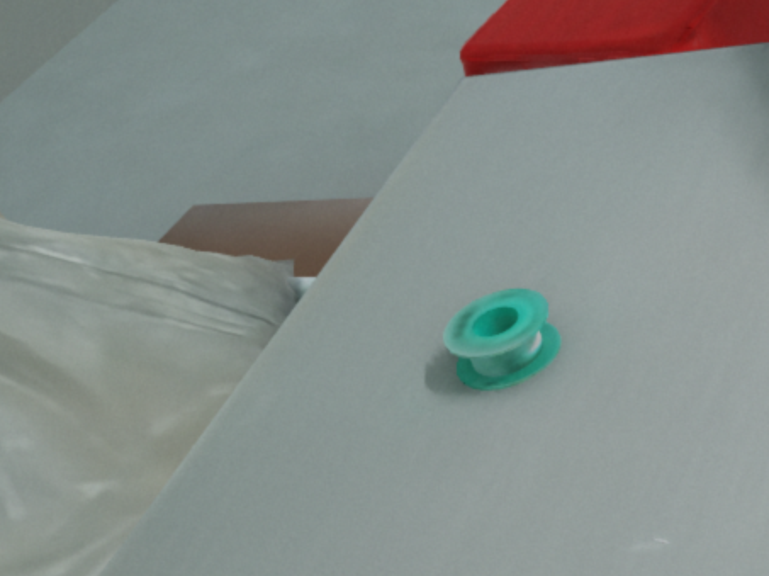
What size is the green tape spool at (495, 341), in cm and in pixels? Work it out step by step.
Physical size ≈ 4.9 cm
Edge pixels: (456, 356), (546, 322)
Size in the image = √((546 - 456)² + (356 - 322)²) = 96 px
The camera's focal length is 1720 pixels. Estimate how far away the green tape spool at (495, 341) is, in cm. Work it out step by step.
Depth = focal length · physical size / size in the image = 1720 · 4.9 / 96 = 87.8 cm
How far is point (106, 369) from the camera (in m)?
1.154
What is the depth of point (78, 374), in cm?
113.2
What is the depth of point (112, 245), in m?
1.329
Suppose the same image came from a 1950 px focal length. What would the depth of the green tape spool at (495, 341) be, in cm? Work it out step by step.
Depth = focal length · physical size / size in the image = 1950 · 4.9 / 96 = 99.5 cm
